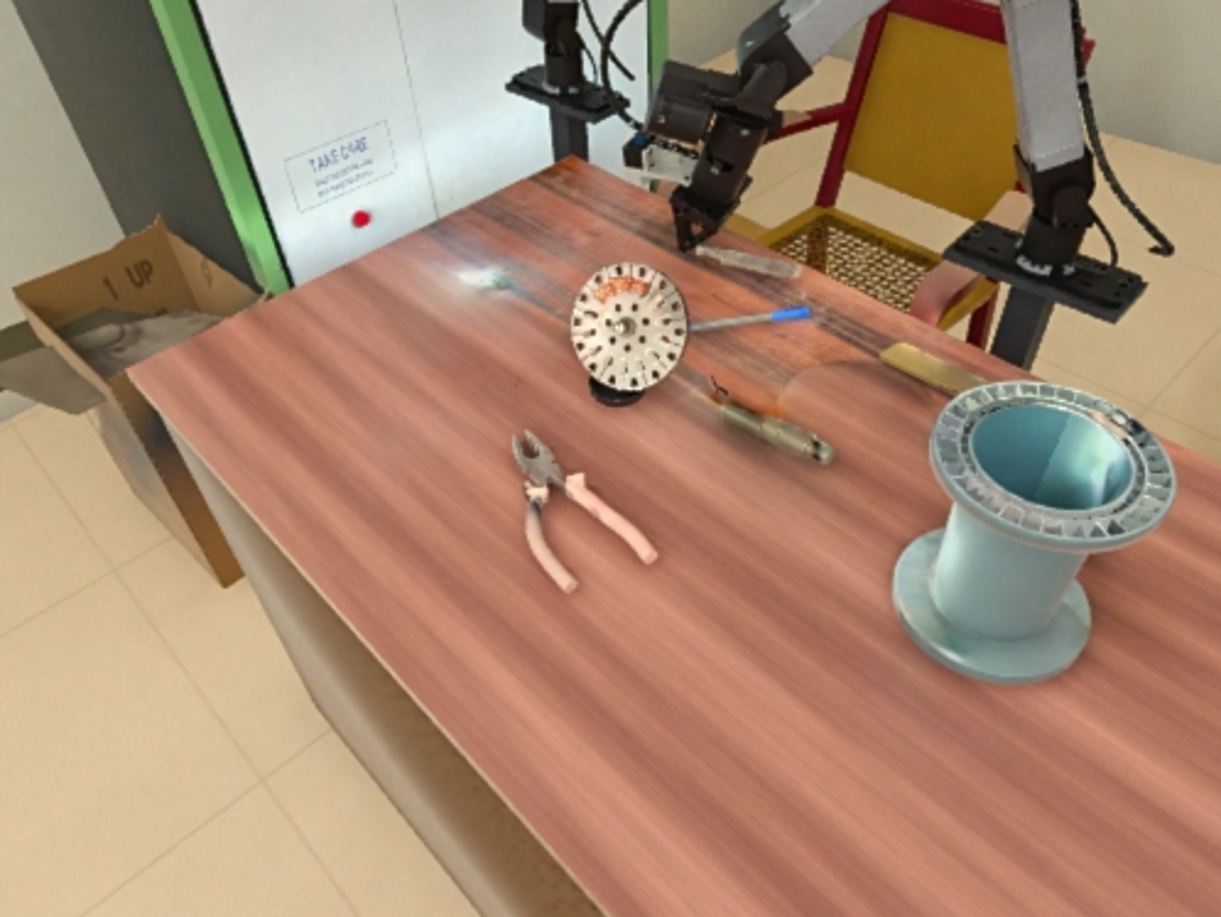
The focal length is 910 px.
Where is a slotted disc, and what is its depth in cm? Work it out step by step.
Position in the image: (626, 329)
Edges: (630, 262), (630, 389)
Size in the image = 389 − 262 = 127 px
True size ≈ 12.8 cm
Depth = focal length × true size / size in the image = 910 × 12.8 / 127 = 91.7 cm
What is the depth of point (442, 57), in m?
1.529
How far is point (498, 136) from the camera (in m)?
1.695
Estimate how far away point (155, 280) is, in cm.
176.0
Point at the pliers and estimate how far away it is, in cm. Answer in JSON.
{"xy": [535, 496], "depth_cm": 83.5}
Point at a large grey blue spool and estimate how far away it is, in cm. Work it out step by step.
Position in the image: (962, 611)
Edges: (933, 656), (1094, 397)
Size in the image = √((1094 − 933)² + (656 − 397)²) = 305 px
True size ≈ 22.8 cm
Depth = focal length × true size / size in the image = 910 × 22.8 / 305 = 68.0 cm
